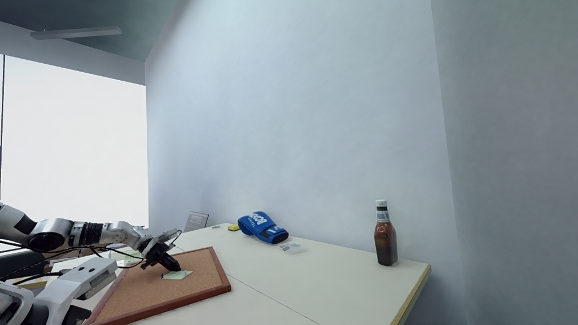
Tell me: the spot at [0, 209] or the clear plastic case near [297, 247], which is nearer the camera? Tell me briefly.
That would be the spot at [0, 209].

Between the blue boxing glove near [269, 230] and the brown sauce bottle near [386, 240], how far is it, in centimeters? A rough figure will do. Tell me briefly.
Straight line: 51cm.

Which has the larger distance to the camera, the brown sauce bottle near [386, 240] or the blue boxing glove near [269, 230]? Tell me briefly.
The blue boxing glove.

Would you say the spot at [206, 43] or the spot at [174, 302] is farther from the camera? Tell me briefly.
The spot at [206, 43], by depth.

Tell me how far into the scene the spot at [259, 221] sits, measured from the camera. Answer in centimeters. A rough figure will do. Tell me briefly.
Roughly 101cm from the viewpoint.

